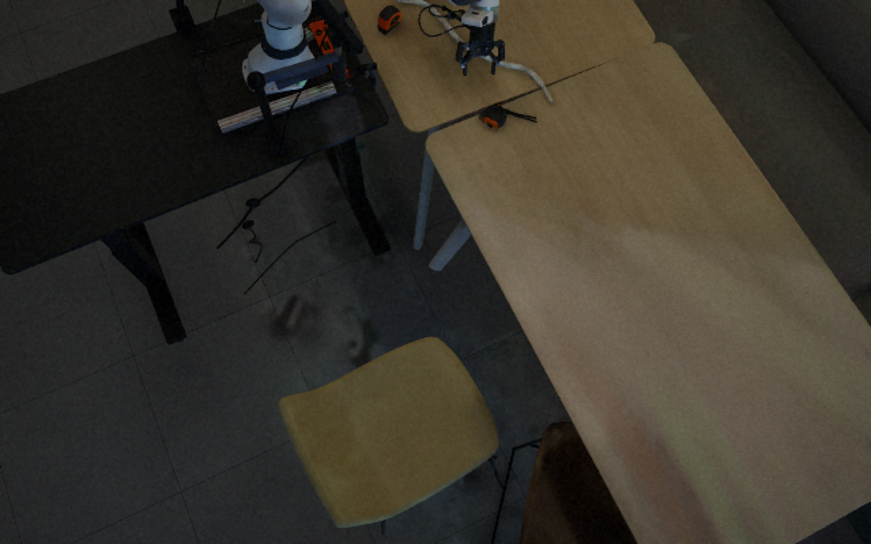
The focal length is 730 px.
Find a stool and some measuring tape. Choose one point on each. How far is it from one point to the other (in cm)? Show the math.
Stool: pixel (389, 461), depth ~ 217.8 cm
Measuring tape: pixel (491, 112), depth ~ 227.7 cm
Difference in the image plane ~ 111.1 cm
Depth difference = 227.7 - 217.8 = 9.9 cm
Straight-line distance = sqrt(difference in the image plane**2 + depth difference**2) = sqrt(111.1**2 + 9.9**2) = 111.5 cm
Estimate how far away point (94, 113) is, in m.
2.249
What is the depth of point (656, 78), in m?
2.376
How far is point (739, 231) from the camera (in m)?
2.188
